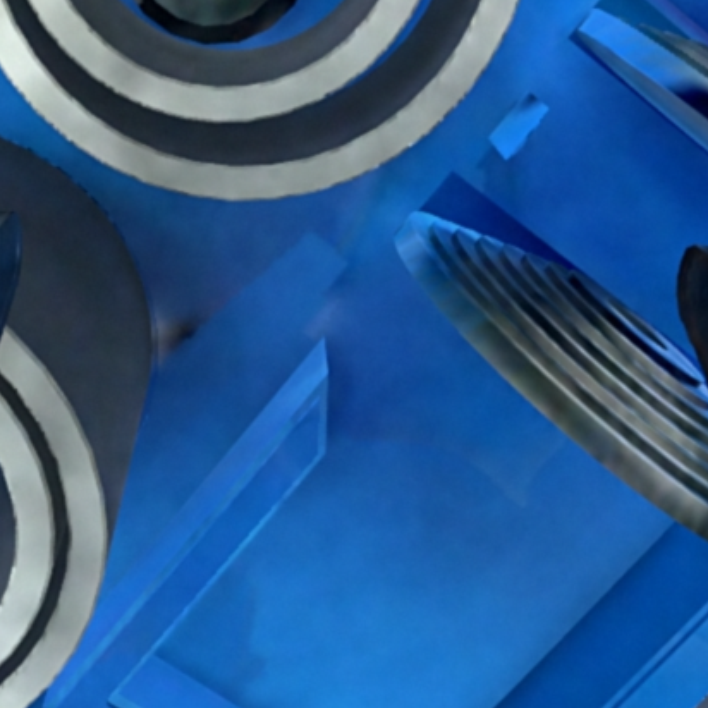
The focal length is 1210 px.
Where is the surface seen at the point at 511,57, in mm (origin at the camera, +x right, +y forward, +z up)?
(28, 222, 54)

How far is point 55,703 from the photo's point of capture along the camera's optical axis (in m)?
0.25

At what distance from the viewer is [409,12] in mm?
181

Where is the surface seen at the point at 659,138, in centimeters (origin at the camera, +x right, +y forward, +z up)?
(5.7, 23.0, 4.1)

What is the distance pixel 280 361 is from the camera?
9.51 inches

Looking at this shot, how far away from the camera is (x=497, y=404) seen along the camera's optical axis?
0.817 feet

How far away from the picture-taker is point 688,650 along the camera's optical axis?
0.24 m

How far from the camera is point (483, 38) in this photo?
180mm

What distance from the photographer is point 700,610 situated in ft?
0.79

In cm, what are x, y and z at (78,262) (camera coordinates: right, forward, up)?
(-4.7, 20.1, 1.6)

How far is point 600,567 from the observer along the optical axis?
26.6 cm

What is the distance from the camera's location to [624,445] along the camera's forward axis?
18.3 cm
